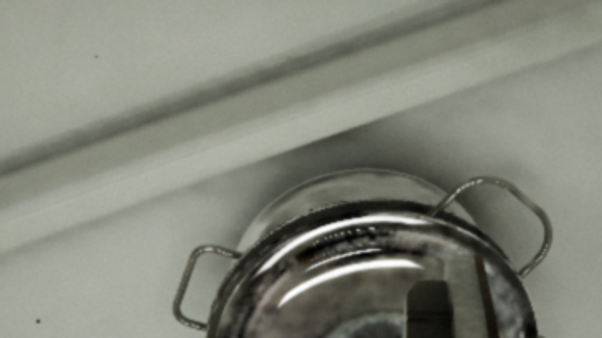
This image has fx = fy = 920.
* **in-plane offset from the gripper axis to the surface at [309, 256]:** left: 6 cm, then down: 3 cm
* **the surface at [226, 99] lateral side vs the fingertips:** left
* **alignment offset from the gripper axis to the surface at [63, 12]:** left: 13 cm, then up: 3 cm
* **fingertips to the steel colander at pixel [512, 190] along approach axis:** 10 cm
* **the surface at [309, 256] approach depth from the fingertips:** 8 cm
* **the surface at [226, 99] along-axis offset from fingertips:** 11 cm
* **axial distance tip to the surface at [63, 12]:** 11 cm
